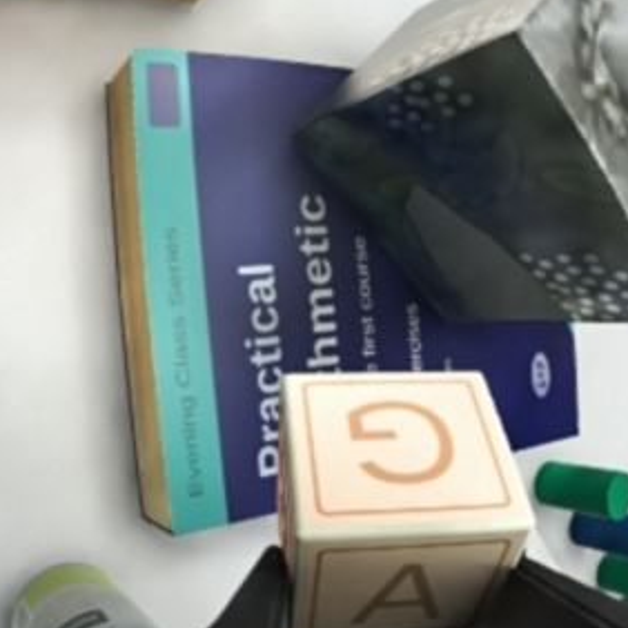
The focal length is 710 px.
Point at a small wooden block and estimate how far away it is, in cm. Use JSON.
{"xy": [406, 548], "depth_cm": 8.1}
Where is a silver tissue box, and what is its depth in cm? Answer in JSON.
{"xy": [484, 177], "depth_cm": 22.7}
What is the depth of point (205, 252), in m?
0.266
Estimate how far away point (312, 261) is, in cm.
28.9
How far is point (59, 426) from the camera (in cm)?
28.3
